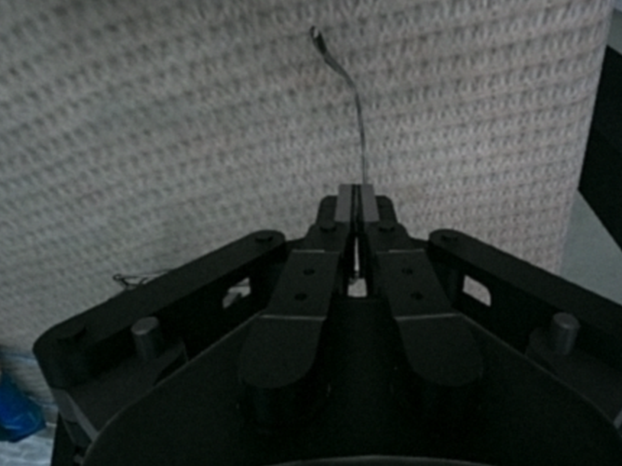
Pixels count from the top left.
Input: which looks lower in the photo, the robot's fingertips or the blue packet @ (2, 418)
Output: The blue packet @ (2, 418)
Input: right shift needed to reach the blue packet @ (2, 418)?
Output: Nope
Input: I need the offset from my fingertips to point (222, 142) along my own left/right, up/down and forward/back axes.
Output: 6.8 cm to the left / 1.5 cm up / 5.3 cm forward
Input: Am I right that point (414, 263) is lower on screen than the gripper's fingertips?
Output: Yep
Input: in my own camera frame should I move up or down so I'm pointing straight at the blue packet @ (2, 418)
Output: Down
